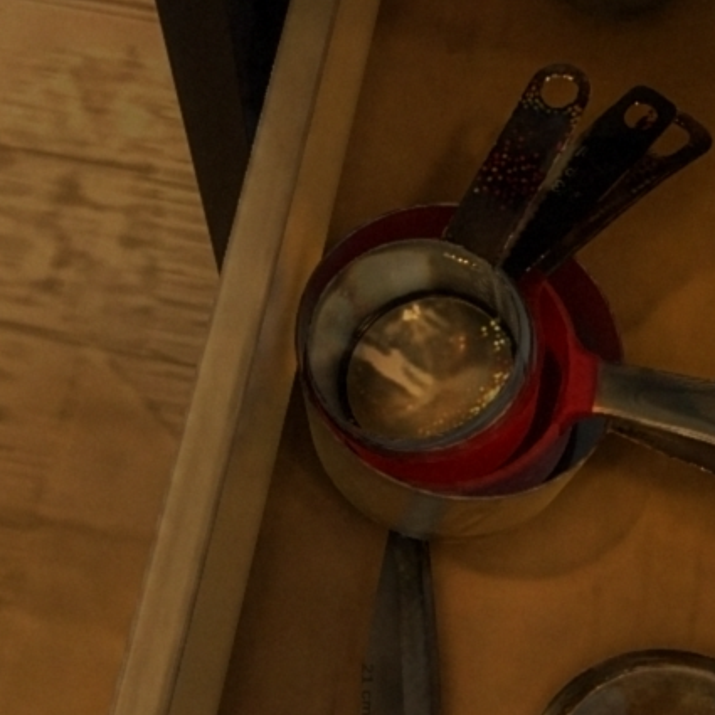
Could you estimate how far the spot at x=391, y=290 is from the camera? 433 mm
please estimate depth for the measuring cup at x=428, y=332 433 mm
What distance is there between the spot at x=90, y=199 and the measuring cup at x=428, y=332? 768 mm
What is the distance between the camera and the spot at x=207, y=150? 533 mm
